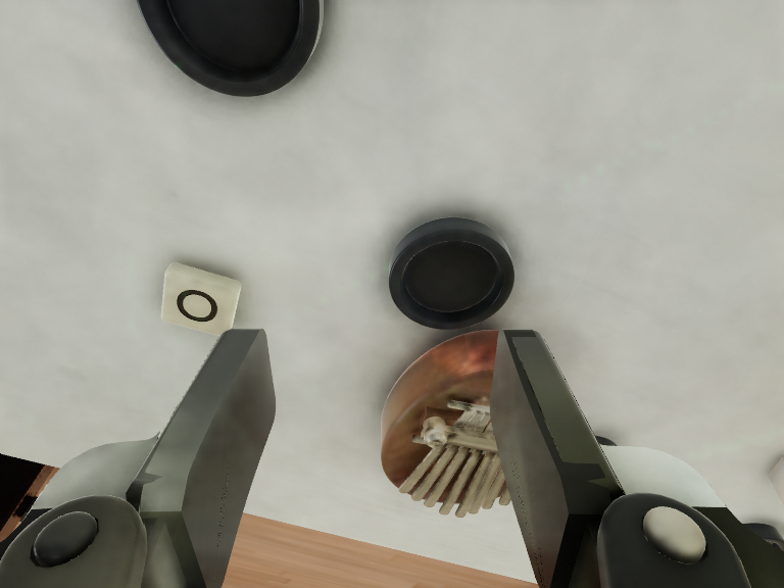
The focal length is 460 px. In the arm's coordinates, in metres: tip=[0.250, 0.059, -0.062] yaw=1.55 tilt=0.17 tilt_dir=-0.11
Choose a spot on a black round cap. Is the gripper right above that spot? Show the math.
Black round cap: at (452, 257)
Spot straight below the gripper: (387, 253)
Gap right in the image ≈ 0.016 m
Gap up in the image ≈ 0.001 m
Image right, in the arm's axes = (cos(yaw), sin(yaw)) = (cos(1.55), sin(1.55)) = (0.021, 1.000)
Image up, in the arm's axes = (-sin(yaw), cos(yaw)) = (-1.000, 0.021)
Move = gap right · image right + gap up · image up = 0.016 · (0.021, 1.000) + 0.001 · (-1.000, 0.021) = (-0.001, 0.016) m
New position = tip + move = (0.250, 0.059) + (-0.001, 0.016) = (0.249, 0.075) m
Length of the move = √((-0.001)² + 0.016²) = 0.016 m
Lined up (within 0.02 m)? 0.016 < 0.02, so yes
